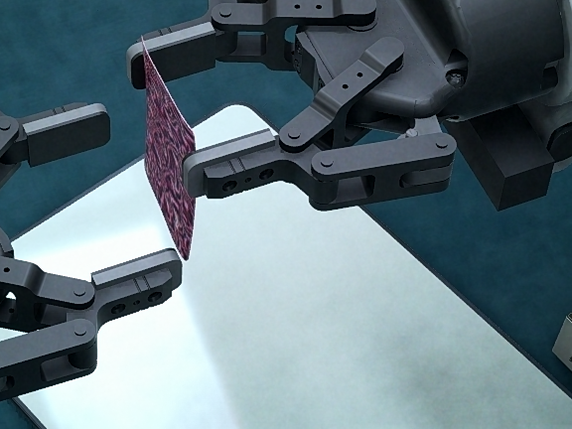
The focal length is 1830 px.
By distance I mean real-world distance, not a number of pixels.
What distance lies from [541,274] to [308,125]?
32.1 cm

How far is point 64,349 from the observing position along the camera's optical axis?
0.72 m

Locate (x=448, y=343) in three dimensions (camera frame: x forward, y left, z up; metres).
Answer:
(0.979, -0.087, -0.069)

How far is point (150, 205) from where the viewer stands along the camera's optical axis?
3.361 feet

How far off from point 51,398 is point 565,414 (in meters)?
0.27

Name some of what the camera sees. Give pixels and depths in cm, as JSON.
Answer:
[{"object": "playing card", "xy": [172, 129], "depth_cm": 74.7}]

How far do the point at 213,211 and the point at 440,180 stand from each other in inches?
11.92

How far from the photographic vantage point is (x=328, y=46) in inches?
29.97

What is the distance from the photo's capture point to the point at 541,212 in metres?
1.04

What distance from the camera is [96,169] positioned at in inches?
41.13

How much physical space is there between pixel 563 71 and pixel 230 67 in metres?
0.35

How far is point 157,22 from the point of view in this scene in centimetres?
111.6

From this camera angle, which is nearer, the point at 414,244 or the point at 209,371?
the point at 209,371

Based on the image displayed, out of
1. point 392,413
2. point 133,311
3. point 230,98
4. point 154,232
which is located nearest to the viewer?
point 133,311

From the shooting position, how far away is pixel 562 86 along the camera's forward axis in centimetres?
78.3

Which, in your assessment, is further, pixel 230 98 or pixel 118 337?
pixel 230 98

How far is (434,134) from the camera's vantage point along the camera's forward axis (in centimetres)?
73.4

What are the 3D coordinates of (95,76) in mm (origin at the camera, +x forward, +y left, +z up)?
(1087, 113, 82)
